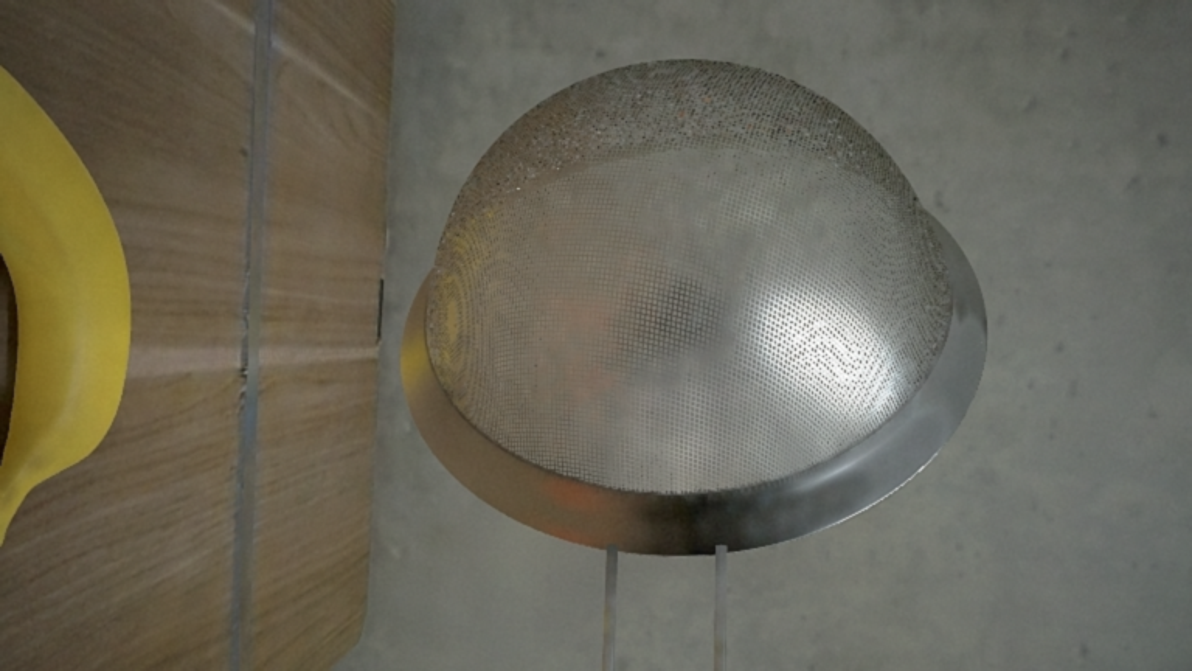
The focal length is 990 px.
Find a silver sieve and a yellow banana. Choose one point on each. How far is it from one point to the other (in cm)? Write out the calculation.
Silver sieve: pixel (755, 513), depth ~ 18.9 cm
Yellow banana: pixel (83, 344), depth ~ 33.6 cm
Offset in the image plane ~ 20.6 cm
Depth offset = 33.6 - 18.9 = 14.7 cm
Total distance = sqrt(offset in the image plane**2 + depth offset**2) = sqrt(20.6**2 + 14.7**2) = 25.3 cm
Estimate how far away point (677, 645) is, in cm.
74.1
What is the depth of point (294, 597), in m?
0.61
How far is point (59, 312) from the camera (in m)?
0.33
